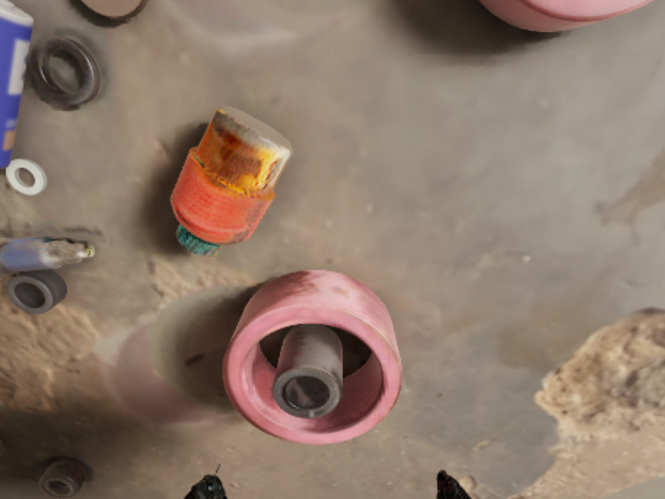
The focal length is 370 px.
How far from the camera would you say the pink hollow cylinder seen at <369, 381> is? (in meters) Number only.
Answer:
0.158
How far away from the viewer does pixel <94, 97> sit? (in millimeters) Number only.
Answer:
129
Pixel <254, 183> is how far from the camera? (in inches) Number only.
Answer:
4.6
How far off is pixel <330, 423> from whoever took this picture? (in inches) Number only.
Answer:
6.1
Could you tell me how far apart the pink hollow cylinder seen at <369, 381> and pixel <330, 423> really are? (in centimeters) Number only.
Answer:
2.4
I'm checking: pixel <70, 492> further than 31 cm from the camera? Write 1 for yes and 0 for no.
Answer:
0
